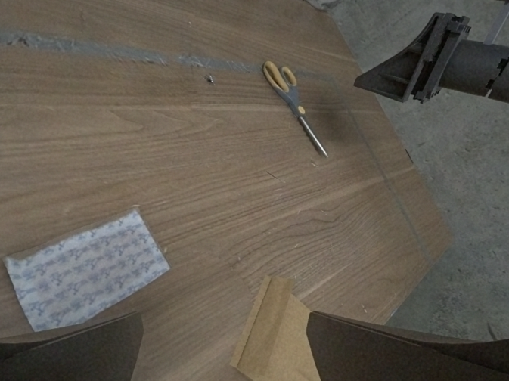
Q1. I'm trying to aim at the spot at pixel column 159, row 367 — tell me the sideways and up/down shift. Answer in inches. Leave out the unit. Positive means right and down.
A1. (-2.1, +5.9)

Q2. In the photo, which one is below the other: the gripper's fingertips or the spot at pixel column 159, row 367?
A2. the spot at pixel column 159, row 367

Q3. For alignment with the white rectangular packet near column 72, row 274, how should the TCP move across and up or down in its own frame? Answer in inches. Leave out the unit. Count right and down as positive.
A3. (-4.7, +2.8)

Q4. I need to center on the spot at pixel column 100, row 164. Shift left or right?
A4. left

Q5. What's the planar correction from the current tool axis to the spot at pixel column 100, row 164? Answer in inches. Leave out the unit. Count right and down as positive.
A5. (-4.7, +0.6)

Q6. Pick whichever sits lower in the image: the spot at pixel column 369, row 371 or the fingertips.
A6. the spot at pixel column 369, row 371

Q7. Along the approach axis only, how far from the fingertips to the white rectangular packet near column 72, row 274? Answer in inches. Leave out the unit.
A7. 4.3

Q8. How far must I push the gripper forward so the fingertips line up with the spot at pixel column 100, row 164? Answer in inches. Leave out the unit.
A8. 8.1

